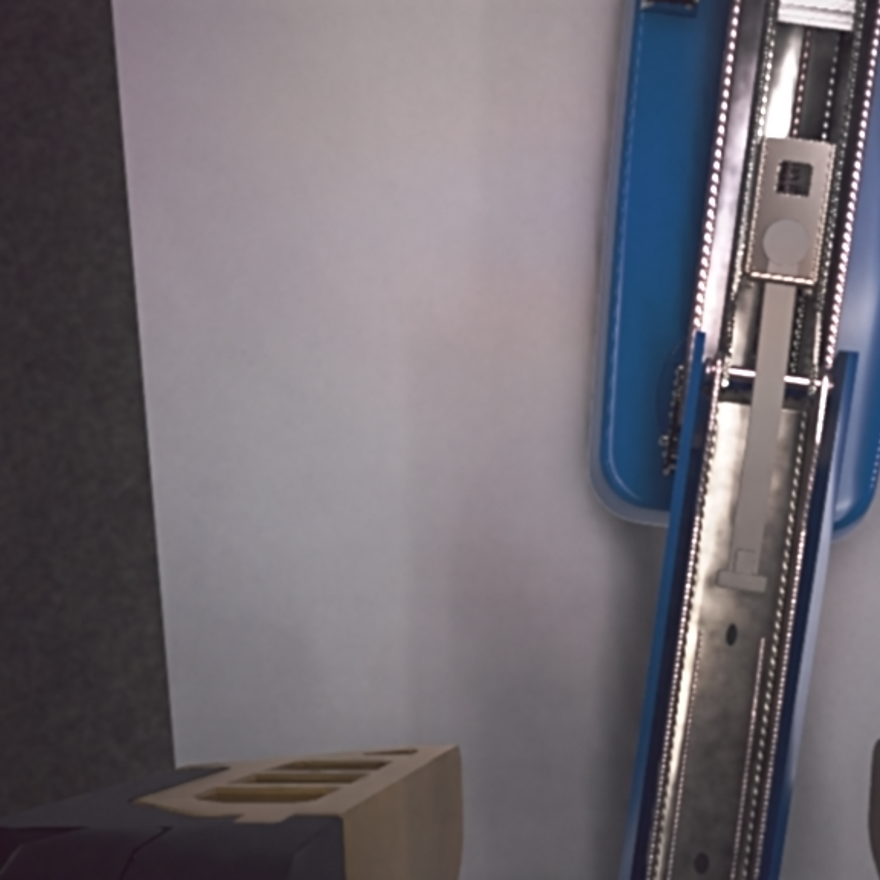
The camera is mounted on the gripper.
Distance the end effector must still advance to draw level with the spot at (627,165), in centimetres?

Around 6.8cm.

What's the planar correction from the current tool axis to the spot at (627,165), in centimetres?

Left: 0.4cm and up: 7.9cm.

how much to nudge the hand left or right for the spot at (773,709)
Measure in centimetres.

Right: 1.8cm.

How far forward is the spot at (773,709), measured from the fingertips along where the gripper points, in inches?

Around 1.3in.

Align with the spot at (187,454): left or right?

Left.

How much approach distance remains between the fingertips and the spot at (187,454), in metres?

Around 0.070m.

